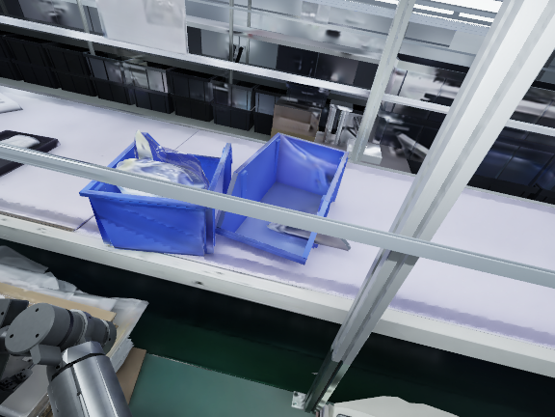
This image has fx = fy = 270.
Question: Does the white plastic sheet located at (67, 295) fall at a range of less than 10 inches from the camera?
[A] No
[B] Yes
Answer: A

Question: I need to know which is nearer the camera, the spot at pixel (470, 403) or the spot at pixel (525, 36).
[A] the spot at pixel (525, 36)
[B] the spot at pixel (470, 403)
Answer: A

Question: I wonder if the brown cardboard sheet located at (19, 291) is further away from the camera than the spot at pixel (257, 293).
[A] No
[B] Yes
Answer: B

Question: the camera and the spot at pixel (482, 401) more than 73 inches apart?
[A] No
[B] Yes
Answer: A

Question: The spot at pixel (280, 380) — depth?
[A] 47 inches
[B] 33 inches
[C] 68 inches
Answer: B

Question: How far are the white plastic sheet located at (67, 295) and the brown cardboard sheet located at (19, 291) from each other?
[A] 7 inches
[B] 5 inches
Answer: B

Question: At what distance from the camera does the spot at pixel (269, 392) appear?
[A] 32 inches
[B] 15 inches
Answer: A

